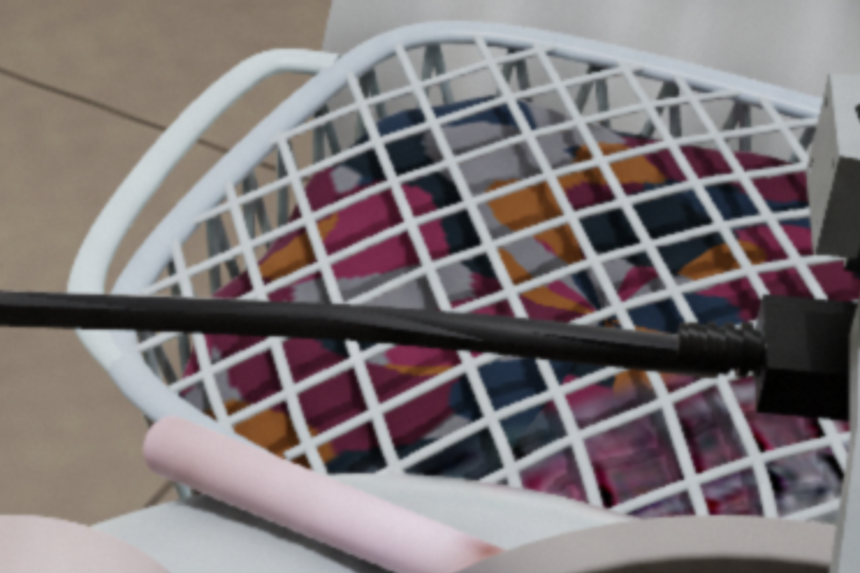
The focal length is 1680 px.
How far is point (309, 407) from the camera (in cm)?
72.8
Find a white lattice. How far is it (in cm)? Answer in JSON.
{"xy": [770, 96], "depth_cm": 82.3}
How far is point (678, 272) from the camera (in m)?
0.770
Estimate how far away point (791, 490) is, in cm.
67.7
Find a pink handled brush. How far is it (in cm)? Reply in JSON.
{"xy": [253, 486], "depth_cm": 54.2}
